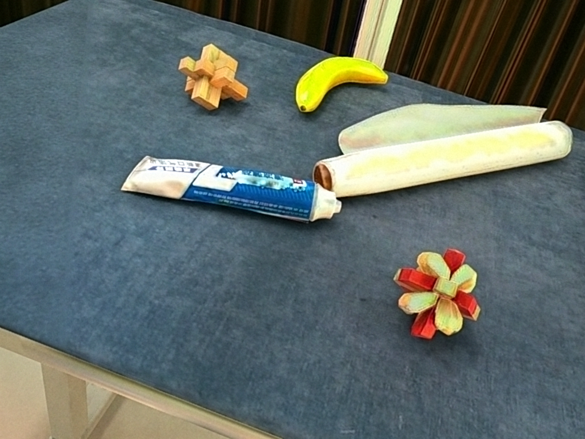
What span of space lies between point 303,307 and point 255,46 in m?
0.517

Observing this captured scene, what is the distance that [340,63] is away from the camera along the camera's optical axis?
761mm

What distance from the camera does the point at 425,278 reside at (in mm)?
415

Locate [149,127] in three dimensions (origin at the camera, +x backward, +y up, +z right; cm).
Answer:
(-60.6, 9.9, -15.4)

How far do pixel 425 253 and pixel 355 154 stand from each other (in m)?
0.164

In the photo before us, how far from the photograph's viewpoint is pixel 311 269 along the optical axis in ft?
1.560

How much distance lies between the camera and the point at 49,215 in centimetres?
46.9

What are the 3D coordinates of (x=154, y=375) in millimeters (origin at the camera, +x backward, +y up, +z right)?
(-368, -101, -90)

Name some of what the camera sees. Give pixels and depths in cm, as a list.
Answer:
- yellow banana (322, 83): 70.4 cm
- wooden burr puzzle (213, 78): 63.6 cm
- white paper roll (442, 140): 61.4 cm

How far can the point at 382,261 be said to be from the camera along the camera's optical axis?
50.1 cm

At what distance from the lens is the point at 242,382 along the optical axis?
37.6 cm

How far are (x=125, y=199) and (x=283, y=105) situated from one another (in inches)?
10.77

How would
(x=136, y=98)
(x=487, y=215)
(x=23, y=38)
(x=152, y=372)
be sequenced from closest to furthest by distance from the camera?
(x=152, y=372) → (x=487, y=215) → (x=136, y=98) → (x=23, y=38)

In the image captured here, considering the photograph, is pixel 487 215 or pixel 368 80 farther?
pixel 368 80

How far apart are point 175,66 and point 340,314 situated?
0.445 metres

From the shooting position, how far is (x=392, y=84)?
81.9cm

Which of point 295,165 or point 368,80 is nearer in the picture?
point 295,165

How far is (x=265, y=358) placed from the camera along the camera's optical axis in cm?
39.4
